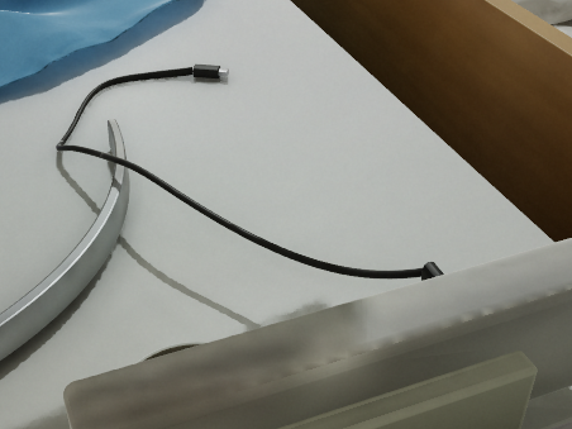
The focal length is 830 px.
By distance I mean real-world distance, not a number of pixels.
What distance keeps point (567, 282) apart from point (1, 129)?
38.7cm

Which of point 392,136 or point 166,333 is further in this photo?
point 392,136

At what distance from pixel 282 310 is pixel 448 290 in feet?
0.38

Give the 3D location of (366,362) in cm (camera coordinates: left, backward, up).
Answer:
(-2.9, -30.2, -5.4)

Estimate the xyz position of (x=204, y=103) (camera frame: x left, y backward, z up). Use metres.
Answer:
(0.058, -0.587, 0.079)

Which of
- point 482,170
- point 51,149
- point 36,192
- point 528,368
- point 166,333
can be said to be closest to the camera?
point 528,368

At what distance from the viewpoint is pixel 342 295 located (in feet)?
1.41

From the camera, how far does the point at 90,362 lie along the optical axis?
0.39 m

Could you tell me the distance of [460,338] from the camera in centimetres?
31.7

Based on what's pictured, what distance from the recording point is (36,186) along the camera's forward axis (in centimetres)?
50.3

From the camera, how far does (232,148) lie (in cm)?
54.0

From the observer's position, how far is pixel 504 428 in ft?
1.11

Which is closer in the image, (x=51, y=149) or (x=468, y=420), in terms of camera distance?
(x=468, y=420)

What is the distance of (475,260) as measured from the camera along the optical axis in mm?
453

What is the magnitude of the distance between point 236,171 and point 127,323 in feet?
0.47

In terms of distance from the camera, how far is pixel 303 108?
58.2 cm

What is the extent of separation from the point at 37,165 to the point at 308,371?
0.29 metres

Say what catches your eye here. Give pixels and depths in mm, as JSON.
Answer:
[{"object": "black cable", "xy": [213, 71], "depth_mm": 609}]
